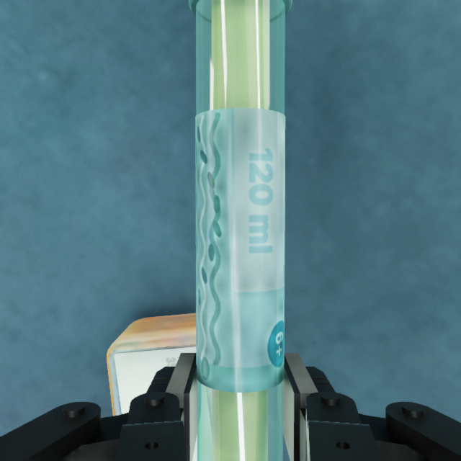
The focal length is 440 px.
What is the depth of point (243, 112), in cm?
12.3
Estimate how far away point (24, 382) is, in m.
0.265
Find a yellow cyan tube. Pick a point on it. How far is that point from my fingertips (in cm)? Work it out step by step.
Where the fingertips would meet: pixel (239, 388), depth ≈ 14.7 cm
Yellow cyan tube: pixel (243, 387), depth ≈ 12.7 cm
Ahead = object depth − fingertip depth = 12.7 − 14.7 = -2.0 cm
Right of the fingertips ≈ 0.1 cm
Down from the fingertips ≈ -0.7 cm
Straight-line distance = √(ahead² + right² + down²) = √((-2.0)² + 0.1² + (-0.7)²) = 2.1 cm
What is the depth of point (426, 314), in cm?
25.8
